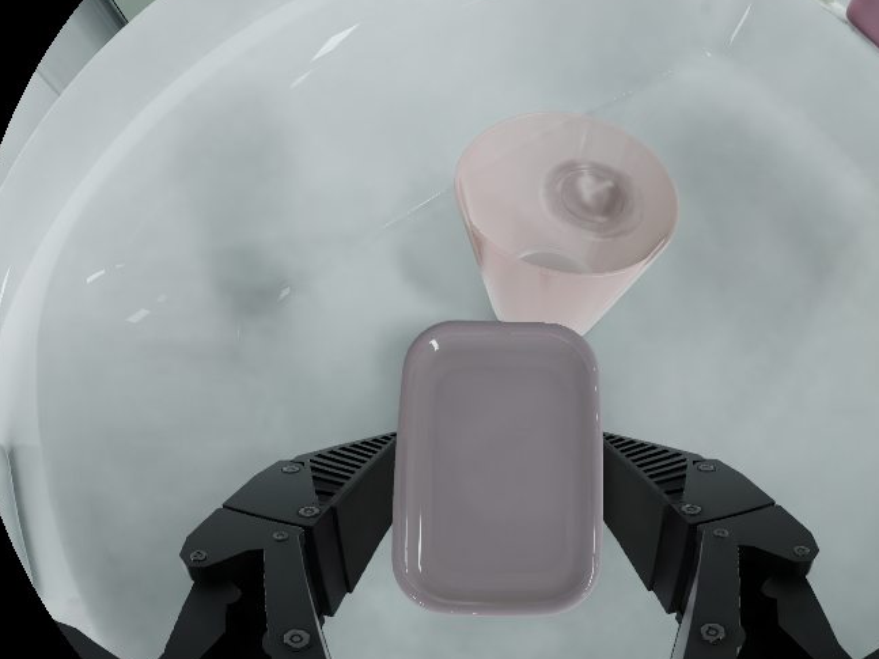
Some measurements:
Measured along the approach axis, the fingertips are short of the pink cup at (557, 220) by 0.05 meters.
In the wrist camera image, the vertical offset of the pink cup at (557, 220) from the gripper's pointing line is 0.11 meters up.
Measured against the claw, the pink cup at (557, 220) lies right.
